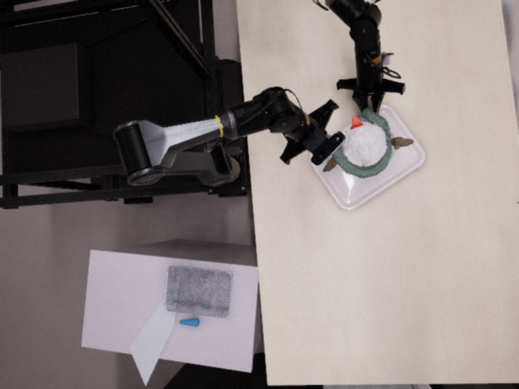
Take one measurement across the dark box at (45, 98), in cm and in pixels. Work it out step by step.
Physical size ≈ 24.2 cm
Endpoints: (44, 47), (47, 129)
Apparent size = √((47 − 44)² + (129 − 47)²) = 82 px
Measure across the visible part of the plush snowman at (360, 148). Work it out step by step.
Physical size ≈ 10.0 cm
Endpoints: (355, 164), (370, 123)
Apparent size = √((370 − 355)² + (164 − 123)²) = 44 px
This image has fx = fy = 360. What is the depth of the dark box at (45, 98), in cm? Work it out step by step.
Distance from the camera = focal length × physical size ÷ apparent size = 360 × 24.2 ÷ 82 = 106.2 cm
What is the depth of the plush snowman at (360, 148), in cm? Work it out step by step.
Distance from the camera = focal length × physical size ÷ apparent size = 360 × 10.0 ÷ 44 = 81.8 cm
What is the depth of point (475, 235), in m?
0.931
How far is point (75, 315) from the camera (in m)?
1.905
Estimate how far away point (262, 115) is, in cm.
61.7
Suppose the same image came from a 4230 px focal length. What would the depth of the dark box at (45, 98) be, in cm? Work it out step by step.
Distance from the camera = focal length × physical size ÷ apparent size = 4230 × 24.2 ÷ 82 = 1248.4 cm
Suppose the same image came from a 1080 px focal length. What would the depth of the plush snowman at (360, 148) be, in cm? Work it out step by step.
Distance from the camera = focal length × physical size ÷ apparent size = 1080 × 10.0 ÷ 44 = 245.5 cm
